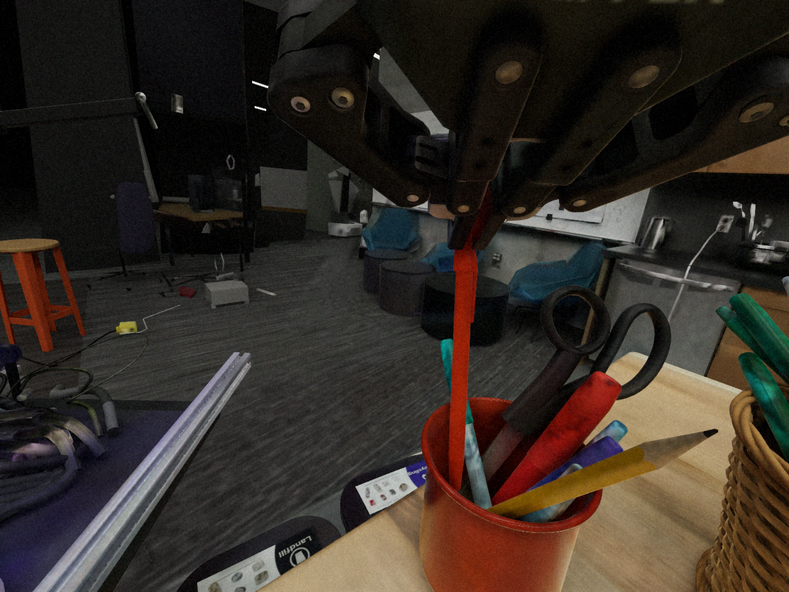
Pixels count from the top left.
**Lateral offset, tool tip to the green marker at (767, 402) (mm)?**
right by 149

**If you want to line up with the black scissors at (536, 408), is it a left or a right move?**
right

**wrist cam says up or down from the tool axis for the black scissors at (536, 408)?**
down

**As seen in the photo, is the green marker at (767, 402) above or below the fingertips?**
below

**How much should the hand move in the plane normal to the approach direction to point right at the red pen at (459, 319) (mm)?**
left by 3; down by 41

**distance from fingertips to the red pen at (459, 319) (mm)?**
42

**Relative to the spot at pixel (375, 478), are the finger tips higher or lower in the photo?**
higher

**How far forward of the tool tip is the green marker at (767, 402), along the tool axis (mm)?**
23

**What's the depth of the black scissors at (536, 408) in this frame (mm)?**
198

